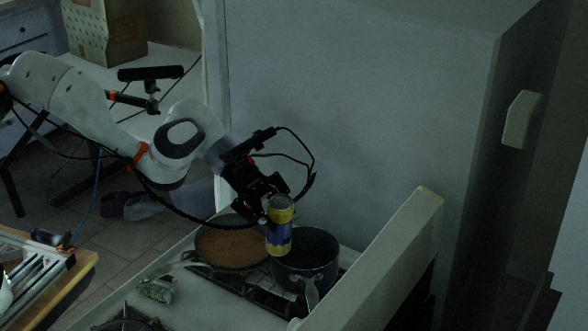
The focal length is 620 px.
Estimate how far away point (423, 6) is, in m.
1.35
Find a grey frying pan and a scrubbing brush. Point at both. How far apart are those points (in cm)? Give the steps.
Grey frying pan: pixel (165, 270), depth ≈ 138.2 cm
Scrubbing brush: pixel (157, 291), depth ≈ 144.3 cm
Difference in the image plane ≈ 6.8 cm
Depth difference = 144.3 − 138.2 = 6.1 cm
Total distance = √(difference in the image plane² + depth difference²) = √(6.8² + 6.1²) = 9.1 cm
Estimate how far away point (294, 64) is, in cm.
148.7
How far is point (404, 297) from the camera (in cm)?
132.7
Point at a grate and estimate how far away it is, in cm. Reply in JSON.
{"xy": [125, 313], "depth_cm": 137.9}
